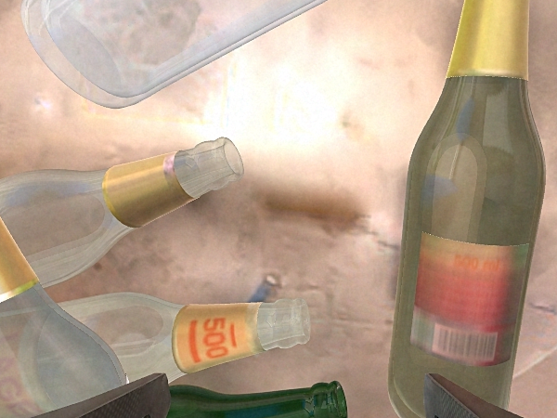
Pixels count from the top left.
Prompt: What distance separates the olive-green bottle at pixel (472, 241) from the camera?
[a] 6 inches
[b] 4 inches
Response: [a]

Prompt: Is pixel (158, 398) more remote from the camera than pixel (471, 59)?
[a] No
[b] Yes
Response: [a]

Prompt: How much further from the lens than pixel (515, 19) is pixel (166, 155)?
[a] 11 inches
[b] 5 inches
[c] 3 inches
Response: [c]

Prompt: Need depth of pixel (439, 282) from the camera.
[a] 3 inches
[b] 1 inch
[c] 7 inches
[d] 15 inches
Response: [c]

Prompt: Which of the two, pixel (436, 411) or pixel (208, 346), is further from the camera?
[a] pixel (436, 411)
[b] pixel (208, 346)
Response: [b]

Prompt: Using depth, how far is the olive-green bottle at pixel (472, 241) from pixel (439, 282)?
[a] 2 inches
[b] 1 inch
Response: [b]

